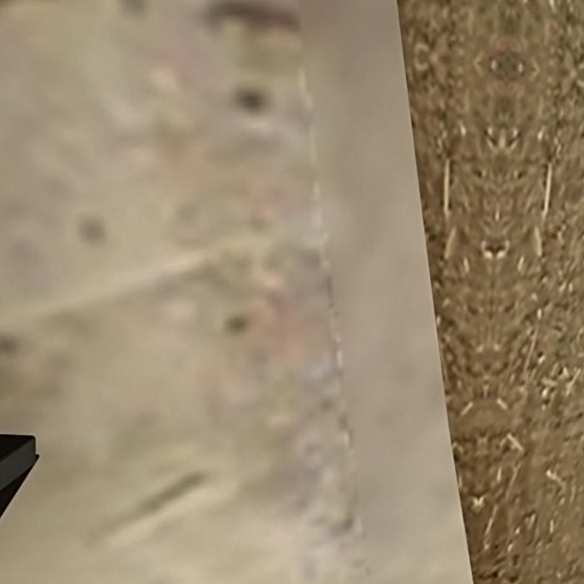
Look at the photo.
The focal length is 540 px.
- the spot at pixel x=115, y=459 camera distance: 164mm.
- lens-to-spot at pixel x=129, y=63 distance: 121mm.
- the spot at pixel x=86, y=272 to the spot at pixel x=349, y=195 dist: 72mm.
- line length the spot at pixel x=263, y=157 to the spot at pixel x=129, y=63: 39mm.
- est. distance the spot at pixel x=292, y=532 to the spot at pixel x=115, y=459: 68mm.
